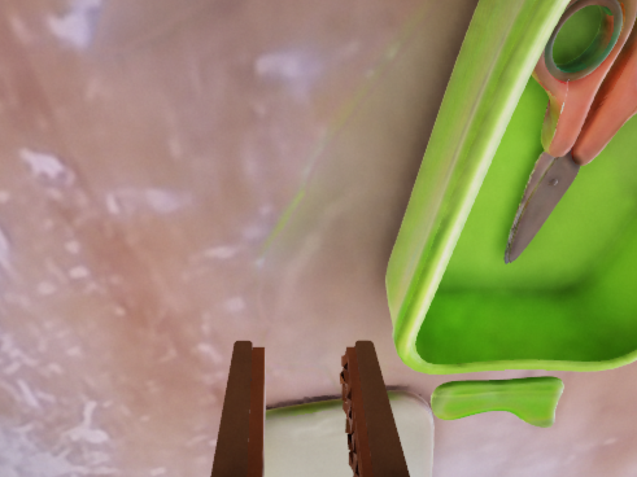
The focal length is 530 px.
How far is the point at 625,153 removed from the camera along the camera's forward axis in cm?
21.6

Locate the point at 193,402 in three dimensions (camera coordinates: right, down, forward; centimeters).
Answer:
(-7.3, 9.6, 30.0)

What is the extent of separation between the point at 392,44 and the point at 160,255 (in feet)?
0.422

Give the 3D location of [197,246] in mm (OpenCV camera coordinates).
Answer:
(-53, 4, 226)

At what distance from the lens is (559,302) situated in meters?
0.258

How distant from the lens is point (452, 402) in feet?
0.764

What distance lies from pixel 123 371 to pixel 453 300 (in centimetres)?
17.5

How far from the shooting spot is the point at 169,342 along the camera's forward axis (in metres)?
0.265

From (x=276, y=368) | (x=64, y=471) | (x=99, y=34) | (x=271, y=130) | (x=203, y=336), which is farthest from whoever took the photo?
(x=64, y=471)

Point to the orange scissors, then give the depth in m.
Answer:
(625, 55), 0.181 m

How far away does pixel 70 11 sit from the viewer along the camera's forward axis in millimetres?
160

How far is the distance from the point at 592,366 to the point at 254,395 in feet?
0.579

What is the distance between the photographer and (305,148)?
0.201m

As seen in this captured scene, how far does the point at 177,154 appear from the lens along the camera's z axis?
0.197 metres

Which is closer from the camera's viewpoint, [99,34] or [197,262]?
[99,34]

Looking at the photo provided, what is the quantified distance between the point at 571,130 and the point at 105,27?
0.163 meters

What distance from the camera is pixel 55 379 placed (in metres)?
0.275

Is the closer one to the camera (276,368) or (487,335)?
(487,335)
